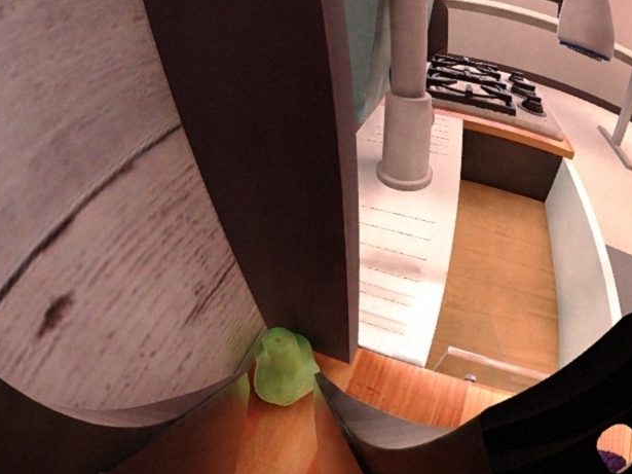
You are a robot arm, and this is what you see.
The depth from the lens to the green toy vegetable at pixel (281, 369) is 114 mm.
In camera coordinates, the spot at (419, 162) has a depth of 218 mm.
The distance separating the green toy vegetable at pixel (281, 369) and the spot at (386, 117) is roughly 183 mm.
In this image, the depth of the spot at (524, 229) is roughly 314 mm.
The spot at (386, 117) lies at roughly 206 mm from the camera.
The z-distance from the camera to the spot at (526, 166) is 323 mm.
